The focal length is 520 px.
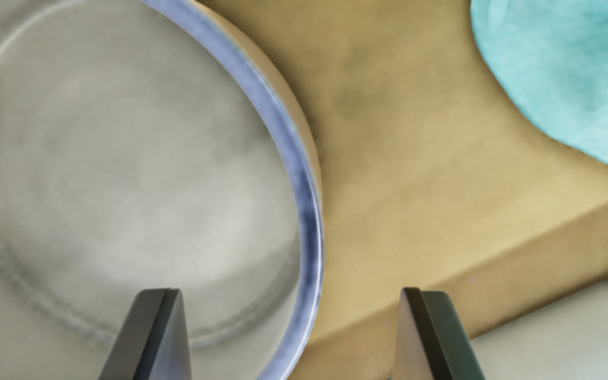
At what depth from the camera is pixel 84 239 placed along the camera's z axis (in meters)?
0.131

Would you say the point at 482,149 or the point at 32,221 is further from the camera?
the point at 32,221

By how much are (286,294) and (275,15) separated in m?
0.062

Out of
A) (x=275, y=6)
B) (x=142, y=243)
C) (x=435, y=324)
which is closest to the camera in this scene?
(x=435, y=324)

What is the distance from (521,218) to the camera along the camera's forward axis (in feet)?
0.373

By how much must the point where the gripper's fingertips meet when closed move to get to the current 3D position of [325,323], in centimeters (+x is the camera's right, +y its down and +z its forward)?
(0.7, 0.8, 4.3)

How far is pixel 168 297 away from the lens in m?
0.078

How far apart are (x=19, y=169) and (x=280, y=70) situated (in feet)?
0.229

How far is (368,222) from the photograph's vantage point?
0.389 ft

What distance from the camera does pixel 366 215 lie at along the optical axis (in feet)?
0.387

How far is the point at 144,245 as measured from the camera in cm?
12.8

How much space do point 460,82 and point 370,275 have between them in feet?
0.159

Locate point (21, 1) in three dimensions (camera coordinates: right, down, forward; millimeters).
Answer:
(-58, -39, 109)

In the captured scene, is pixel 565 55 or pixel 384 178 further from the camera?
pixel 384 178

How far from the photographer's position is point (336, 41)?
105mm

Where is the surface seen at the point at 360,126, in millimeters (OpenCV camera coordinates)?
(12, -13, 110)

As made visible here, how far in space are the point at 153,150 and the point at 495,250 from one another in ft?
0.264

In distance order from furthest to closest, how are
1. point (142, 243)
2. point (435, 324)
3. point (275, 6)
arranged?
point (142, 243) → point (275, 6) → point (435, 324)

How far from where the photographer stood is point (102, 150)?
122mm

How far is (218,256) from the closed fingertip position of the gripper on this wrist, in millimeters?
43

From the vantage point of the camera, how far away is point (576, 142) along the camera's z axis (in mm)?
99

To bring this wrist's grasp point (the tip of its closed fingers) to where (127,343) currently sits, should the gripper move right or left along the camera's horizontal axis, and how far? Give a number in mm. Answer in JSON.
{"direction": "left", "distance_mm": 21}

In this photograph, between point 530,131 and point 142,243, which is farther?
point 142,243

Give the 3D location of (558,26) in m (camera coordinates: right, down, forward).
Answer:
(0.043, -0.027, 0.088)

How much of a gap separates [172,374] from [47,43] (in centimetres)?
8.1

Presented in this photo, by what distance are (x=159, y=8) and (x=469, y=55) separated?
0.058 m

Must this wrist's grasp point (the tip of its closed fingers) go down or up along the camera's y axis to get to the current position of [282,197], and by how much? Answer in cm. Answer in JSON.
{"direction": "up", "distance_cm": 2.3}
